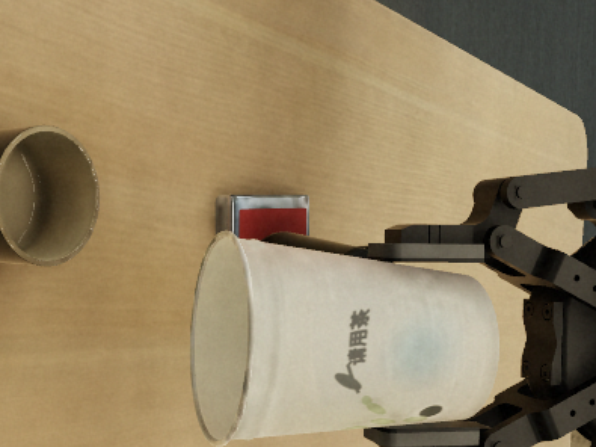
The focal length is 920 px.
[INFO] range to the white paper cup at (393, 367): 30.2 cm.
[INFO] object width the white paper cup at (393, 367): 5.9 cm.
[INFO] real length of the white paper cup at (393, 367): 11.2 cm.
[INFO] the small cup at (30, 218) camera range: 40.5 cm.
